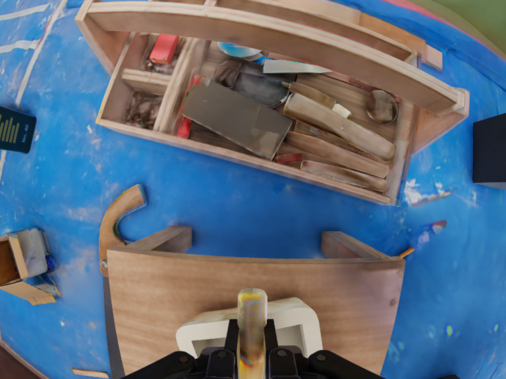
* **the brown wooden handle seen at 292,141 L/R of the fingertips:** right
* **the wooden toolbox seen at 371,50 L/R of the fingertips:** right
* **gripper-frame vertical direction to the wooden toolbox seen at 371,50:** up
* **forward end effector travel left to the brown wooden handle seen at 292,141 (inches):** 8.4
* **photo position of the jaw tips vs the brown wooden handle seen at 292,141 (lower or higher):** lower
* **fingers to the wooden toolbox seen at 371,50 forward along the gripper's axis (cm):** 7.3
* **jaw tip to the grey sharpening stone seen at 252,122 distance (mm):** 266
